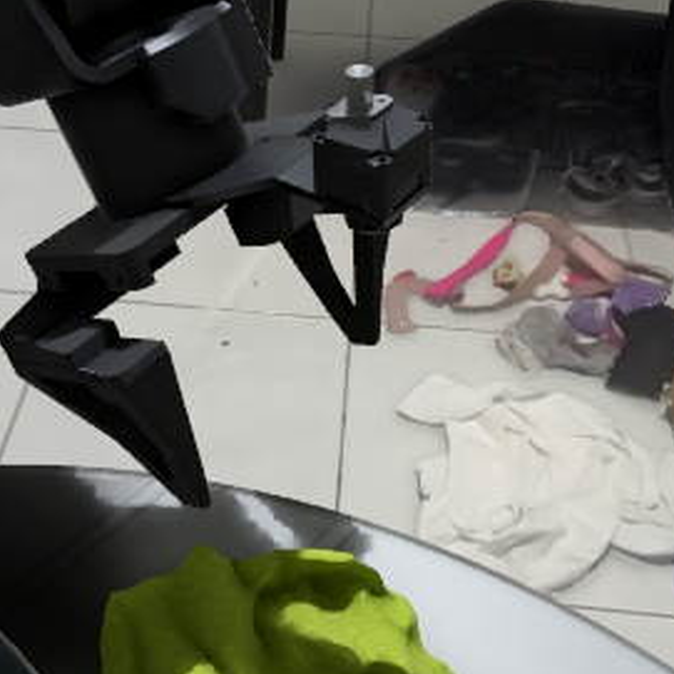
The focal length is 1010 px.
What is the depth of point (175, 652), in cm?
37.7
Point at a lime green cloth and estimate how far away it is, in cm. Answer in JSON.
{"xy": [200, 642], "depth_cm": 38.2}
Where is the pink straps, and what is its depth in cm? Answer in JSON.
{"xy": [548, 222], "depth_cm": 173.4}
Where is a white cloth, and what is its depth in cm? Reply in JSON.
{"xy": [535, 466], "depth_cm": 132.7}
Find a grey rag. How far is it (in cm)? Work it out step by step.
Pixel: (535, 341)
Edge pixels: (512, 322), (598, 380)
Size in the image = √((598 - 512)² + (380 - 322)²) = 104 px
True size ≈ 15.0 cm
Depth = focal length × true size / size in the image = 1010 × 15.0 / 104 = 145.7 cm
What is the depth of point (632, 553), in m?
1.247
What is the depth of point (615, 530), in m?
1.261
